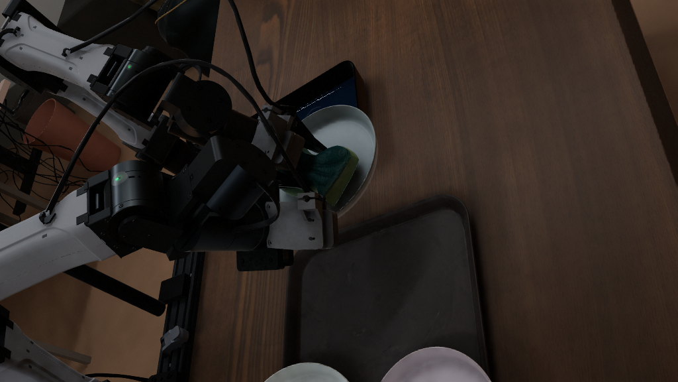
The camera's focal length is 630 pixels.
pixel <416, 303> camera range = 799mm.
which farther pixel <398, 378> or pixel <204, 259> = Pixel <204, 259>.
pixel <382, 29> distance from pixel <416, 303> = 515mm.
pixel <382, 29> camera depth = 1096mm.
